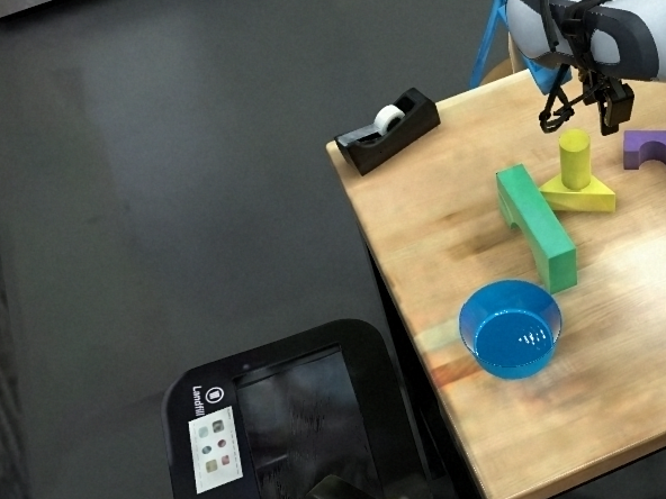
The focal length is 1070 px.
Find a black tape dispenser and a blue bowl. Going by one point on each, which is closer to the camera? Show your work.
Black tape dispenser: pixel (403, 125), depth ≈ 149.1 cm
Blue bowl: pixel (515, 347), depth ≈ 127.0 cm
Depths: 127.0 < 149.1
Answer: blue bowl
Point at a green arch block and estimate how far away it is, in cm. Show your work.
Position in the image: (559, 247)
Opposite edges: (502, 170), (572, 286)
Size in the image = √((572 - 502)² + (286 - 170)²) = 135 px
True size ≈ 16.9 cm
Distance from the camera = focal length × true size / size in the image = 1070 × 16.9 / 135 = 133.9 cm
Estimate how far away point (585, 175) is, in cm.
136.1
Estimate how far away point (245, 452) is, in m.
1.712
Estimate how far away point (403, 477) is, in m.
1.646
